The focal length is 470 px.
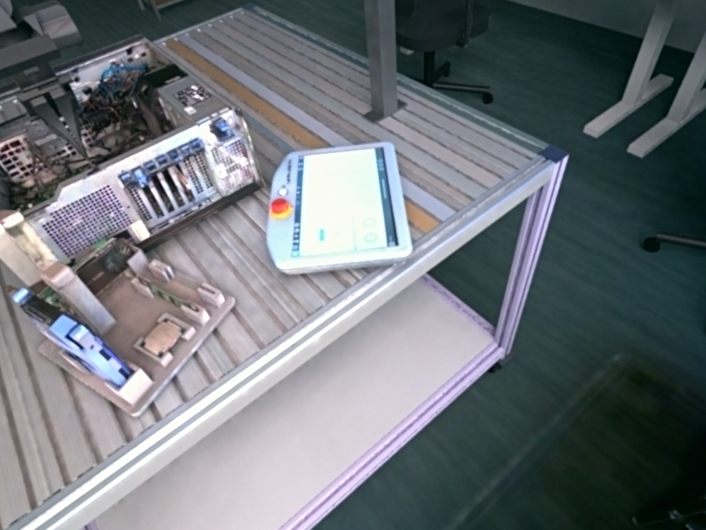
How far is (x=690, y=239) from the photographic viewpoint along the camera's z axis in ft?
5.355

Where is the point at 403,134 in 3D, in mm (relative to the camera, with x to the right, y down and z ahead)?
(106, -273, 966)

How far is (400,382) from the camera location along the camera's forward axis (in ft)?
4.425

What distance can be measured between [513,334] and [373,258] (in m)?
0.800

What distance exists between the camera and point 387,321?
148.3 centimetres

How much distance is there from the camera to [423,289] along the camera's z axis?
1.549 meters

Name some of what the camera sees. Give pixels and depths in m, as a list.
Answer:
- control tablet [360, 207]: 0.784 m
- hard drive [57, 324]: 0.527 m
- silver cpu [165, 329]: 0.679 m

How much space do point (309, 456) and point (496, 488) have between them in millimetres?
514

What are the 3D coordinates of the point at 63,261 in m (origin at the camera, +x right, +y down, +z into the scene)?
(-0.461, -0.007, 0.738)

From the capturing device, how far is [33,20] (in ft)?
2.245

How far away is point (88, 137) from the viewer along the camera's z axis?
1.002 meters

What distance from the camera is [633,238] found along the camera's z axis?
179.4cm

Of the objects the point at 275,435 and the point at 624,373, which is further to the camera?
the point at 624,373

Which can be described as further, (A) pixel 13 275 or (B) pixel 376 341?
(B) pixel 376 341

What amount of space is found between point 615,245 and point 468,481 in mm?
1060

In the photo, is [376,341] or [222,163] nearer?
[222,163]

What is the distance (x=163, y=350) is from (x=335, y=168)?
1.415 ft

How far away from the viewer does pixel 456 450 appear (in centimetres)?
136.3
